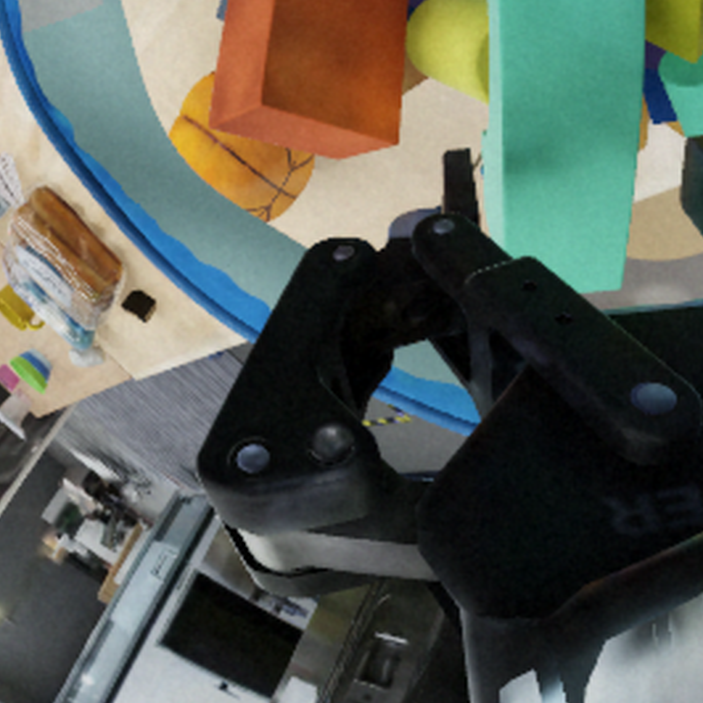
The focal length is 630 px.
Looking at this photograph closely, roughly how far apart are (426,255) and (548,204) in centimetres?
7.2

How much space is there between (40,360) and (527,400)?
1.80m

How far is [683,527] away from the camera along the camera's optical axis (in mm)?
61

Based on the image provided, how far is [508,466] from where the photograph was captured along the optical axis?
7.4 cm

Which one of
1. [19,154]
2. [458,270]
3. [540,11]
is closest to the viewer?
[458,270]

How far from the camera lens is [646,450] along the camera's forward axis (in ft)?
0.22

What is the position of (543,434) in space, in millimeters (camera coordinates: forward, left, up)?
(76, -23, -11)

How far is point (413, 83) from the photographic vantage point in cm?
29.9

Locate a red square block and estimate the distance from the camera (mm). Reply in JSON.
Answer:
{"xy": [313, 67], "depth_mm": 209}

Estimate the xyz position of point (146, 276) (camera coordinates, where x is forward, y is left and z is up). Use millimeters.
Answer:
(939, 316, 104)

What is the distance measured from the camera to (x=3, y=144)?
87.9 centimetres

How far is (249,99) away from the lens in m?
0.20

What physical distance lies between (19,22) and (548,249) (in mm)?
193

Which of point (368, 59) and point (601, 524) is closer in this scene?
point (601, 524)

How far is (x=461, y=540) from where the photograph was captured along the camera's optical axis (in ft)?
0.22

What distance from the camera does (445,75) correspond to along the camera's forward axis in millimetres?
220

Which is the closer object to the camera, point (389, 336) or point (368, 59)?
point (389, 336)

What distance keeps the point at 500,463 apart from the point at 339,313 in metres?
0.04
